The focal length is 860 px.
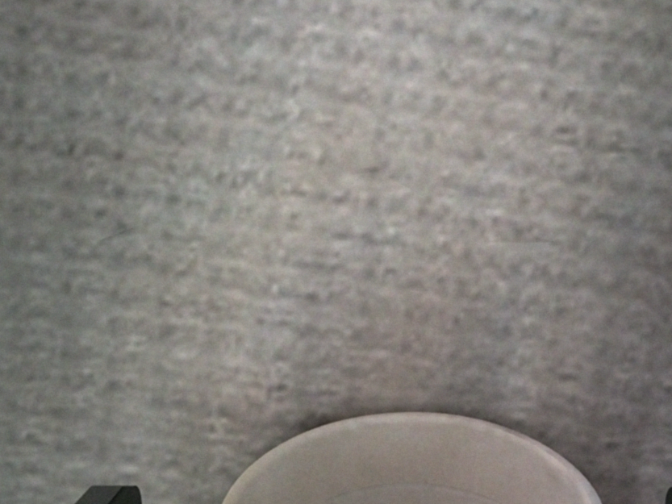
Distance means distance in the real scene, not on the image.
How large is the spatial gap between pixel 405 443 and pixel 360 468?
0.012 metres

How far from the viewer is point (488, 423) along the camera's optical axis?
193 millimetres

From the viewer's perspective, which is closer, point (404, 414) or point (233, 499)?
point (233, 499)

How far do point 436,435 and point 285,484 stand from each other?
0.119 feet

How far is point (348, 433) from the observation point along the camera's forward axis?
19.7 centimetres

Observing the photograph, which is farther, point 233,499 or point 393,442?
point 393,442

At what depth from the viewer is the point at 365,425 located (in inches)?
7.79

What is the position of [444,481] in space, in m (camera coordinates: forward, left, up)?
(0.200, -0.025, -0.054)

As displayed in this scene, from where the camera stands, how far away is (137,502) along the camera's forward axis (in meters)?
0.141

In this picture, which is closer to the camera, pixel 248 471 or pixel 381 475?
pixel 248 471

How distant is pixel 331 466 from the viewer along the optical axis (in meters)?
0.197

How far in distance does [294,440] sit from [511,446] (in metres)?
0.048

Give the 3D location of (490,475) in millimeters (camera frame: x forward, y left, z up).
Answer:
(194, -35, -51)

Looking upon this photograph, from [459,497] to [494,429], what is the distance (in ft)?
0.067

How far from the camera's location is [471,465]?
0.196 metres

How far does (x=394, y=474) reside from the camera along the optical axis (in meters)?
0.202

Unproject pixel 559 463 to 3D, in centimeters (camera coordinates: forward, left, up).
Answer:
(17.8, -4.7, -4.5)

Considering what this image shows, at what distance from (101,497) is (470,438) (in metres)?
0.091

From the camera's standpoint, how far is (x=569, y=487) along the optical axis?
0.572 feet

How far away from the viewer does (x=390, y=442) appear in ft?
0.656
